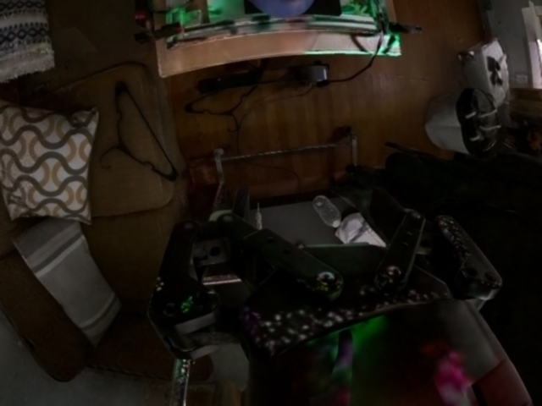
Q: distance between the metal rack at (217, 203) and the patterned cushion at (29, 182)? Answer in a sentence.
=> The real-world distance between the metal rack at (217, 203) and the patterned cushion at (29, 182) is approximately 730 millimeters.
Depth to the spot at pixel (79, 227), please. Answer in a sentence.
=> The camera is separated from the spot at pixel (79, 227) by 821 millimeters.
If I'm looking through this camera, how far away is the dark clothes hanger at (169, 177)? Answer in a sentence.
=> From where the picture was taken, the dark clothes hanger at (169, 177) is about 828 millimeters away.
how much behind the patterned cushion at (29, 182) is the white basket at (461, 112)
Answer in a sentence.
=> The range offset of the white basket at (461, 112) beyond the patterned cushion at (29, 182) is 362 millimeters.
